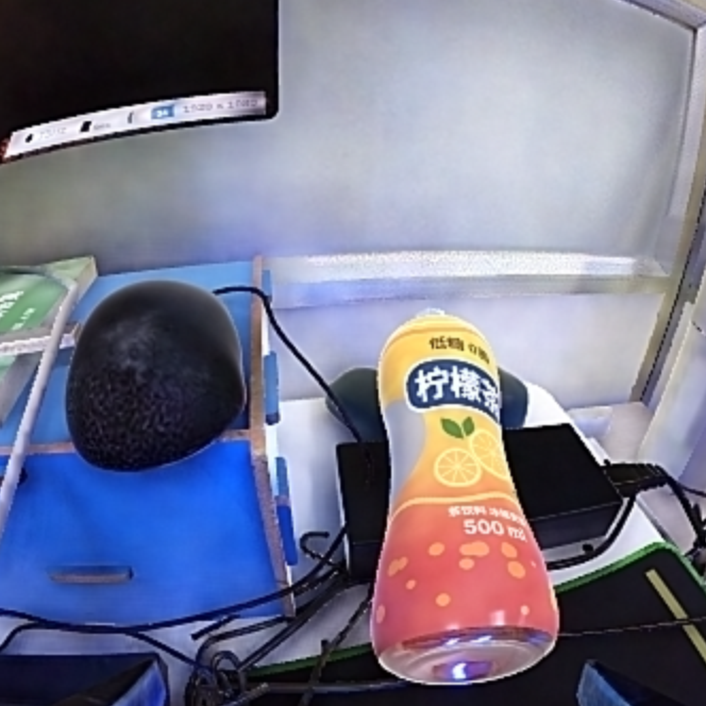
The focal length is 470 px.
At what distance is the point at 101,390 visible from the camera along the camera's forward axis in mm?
131

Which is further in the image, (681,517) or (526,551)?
(681,517)

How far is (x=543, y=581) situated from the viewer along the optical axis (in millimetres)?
138

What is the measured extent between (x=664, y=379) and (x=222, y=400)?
0.476 m

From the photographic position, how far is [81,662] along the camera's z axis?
0.496 ft

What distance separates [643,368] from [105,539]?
50.8 centimetres

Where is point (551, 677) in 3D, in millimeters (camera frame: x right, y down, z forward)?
(90, 150, 169)

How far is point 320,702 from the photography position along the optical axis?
0.165 meters

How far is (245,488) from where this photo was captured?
16.0 cm

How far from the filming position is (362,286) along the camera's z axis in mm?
347

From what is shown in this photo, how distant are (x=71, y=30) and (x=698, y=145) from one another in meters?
0.477

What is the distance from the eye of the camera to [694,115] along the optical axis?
1.027ft

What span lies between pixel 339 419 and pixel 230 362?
18.3 cm

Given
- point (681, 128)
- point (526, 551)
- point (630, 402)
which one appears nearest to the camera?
point (526, 551)

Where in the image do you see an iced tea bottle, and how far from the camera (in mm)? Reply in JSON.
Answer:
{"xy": [466, 570], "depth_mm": 135}

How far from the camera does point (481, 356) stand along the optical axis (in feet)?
0.793

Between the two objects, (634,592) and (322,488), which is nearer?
(634,592)

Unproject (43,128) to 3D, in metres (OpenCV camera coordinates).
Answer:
(-0.147, -0.106, 0.174)

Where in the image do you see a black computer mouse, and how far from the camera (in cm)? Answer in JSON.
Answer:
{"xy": [147, 398], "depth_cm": 13.3}
